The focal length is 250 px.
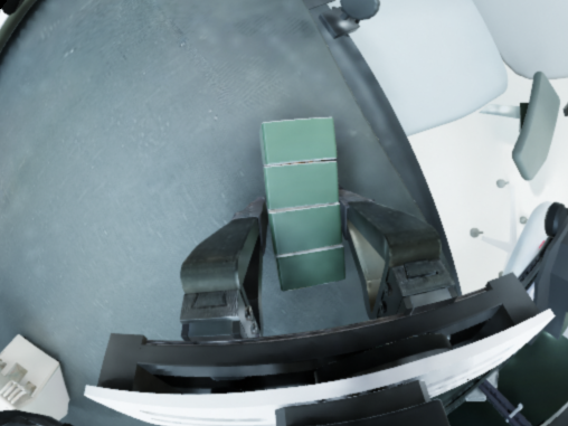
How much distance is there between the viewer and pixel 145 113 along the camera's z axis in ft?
0.492

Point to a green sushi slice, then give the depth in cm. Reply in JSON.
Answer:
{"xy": [293, 238], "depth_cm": 12.6}

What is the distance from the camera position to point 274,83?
6.16 inches

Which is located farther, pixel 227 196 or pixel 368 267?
pixel 227 196

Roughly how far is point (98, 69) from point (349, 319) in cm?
29.2

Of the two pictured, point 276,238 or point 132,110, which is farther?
point 132,110

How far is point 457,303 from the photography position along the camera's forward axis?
63 millimetres

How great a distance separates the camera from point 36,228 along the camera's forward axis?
0.499 feet

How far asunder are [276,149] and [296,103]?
63mm

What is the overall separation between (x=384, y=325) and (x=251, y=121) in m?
0.144

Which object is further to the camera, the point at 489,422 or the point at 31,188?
the point at 489,422

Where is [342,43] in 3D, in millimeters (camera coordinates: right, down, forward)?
(41, -126, 155)

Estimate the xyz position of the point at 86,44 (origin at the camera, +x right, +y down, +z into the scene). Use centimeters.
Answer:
(-16.1, -13.6, 12.8)

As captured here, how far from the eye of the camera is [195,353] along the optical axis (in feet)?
0.203

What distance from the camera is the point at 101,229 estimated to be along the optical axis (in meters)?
0.162

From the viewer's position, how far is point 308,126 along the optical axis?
0.117m

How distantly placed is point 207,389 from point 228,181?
0.416 ft

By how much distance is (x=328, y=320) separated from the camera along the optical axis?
0.658ft

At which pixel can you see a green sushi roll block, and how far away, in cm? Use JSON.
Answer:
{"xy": [297, 268], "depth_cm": 13.0}
